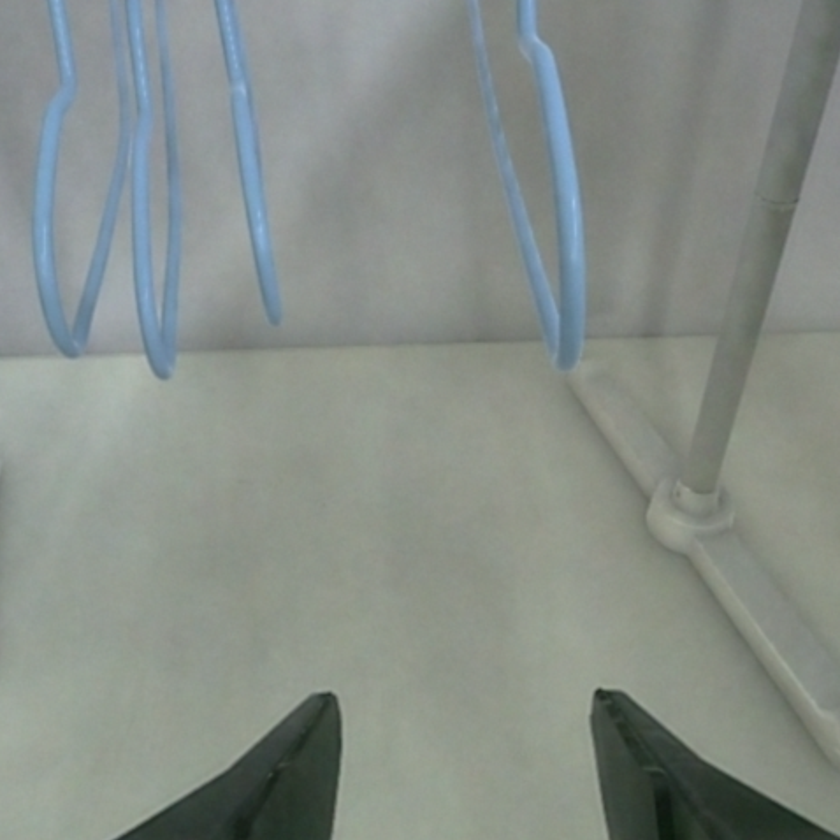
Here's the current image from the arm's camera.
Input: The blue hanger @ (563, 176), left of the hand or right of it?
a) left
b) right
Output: b
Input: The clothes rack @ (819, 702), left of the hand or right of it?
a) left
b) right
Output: b
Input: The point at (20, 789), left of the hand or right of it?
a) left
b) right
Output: a
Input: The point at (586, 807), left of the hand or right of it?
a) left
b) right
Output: b
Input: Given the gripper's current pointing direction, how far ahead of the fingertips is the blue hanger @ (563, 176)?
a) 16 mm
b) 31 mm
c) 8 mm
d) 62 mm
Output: b
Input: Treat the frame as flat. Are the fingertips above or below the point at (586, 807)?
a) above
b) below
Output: a
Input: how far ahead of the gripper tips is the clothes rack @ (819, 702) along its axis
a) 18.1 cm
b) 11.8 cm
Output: a
